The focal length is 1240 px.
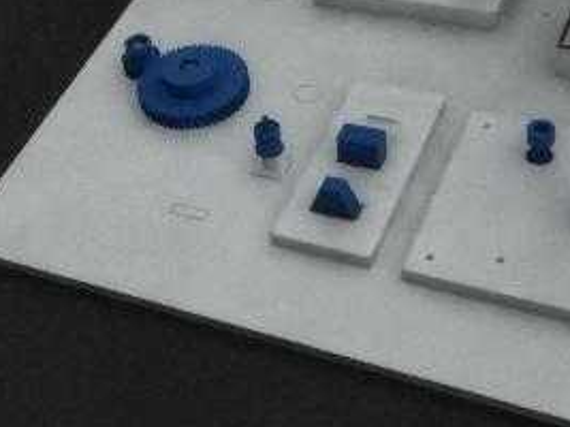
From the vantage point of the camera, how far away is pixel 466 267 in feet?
1.898

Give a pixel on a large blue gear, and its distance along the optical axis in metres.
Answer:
(218, 69), 0.677 metres

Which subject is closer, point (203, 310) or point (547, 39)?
point (203, 310)

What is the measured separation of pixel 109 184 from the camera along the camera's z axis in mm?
651

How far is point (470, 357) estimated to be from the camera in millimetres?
556

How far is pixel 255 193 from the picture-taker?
0.636 m

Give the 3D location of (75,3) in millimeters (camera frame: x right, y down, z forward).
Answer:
(-133, -135, 780)

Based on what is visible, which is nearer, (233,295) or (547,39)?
(233,295)

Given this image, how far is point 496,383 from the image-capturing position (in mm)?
546

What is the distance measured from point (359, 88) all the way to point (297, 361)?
16.8 centimetres

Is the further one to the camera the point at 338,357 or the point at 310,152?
the point at 310,152

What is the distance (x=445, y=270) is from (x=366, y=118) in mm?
109

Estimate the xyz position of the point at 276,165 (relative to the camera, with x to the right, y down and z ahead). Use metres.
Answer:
(-0.005, -0.025, 0.643)

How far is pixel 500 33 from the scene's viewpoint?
2.297ft

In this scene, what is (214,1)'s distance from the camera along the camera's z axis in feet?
2.462

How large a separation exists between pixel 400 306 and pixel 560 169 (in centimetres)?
10.6

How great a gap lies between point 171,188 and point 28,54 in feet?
0.550

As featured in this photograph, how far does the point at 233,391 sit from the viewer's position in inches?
22.20
